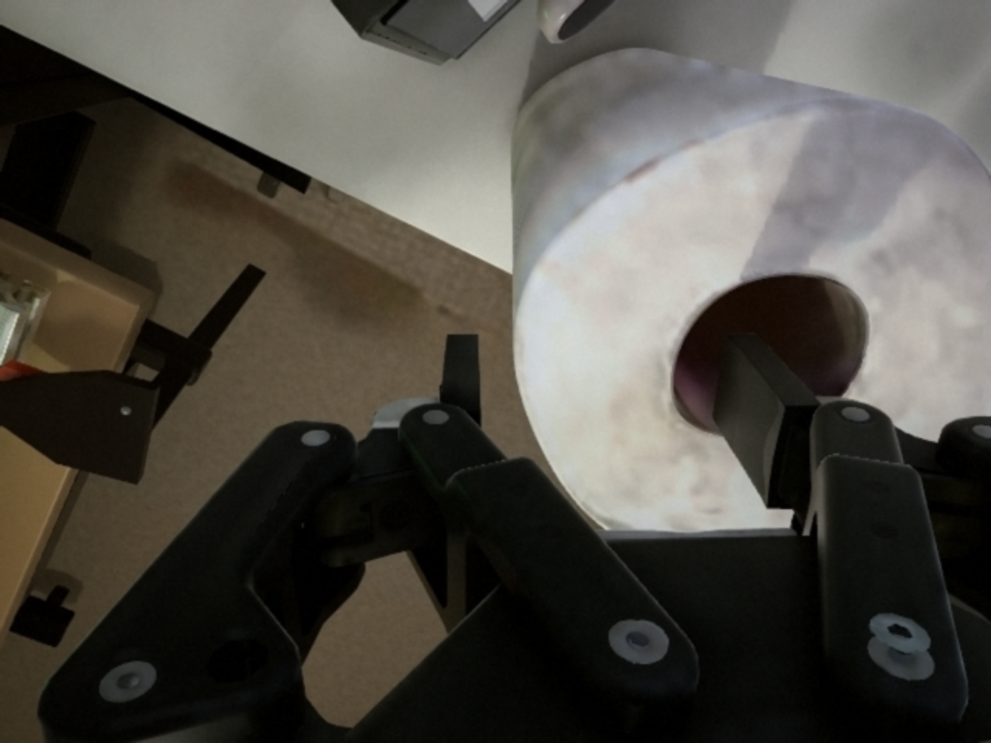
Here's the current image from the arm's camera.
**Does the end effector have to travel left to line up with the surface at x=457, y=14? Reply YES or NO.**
YES.

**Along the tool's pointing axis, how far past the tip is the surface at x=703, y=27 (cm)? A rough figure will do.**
Something like 28 centimeters.

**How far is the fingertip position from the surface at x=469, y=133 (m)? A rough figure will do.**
Something like 0.28 meters.

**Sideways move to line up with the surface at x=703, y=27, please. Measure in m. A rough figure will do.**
0.10 meters to the right.

